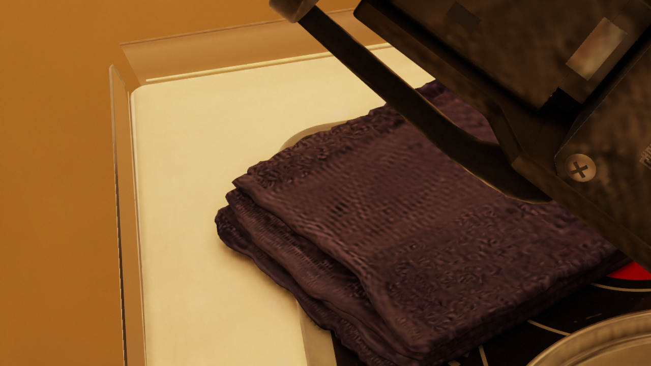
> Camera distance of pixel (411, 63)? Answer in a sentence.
That's 647 mm.
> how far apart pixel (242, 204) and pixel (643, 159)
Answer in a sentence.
It's about 356 mm.
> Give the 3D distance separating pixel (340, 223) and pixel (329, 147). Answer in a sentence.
I'd say 40 mm.
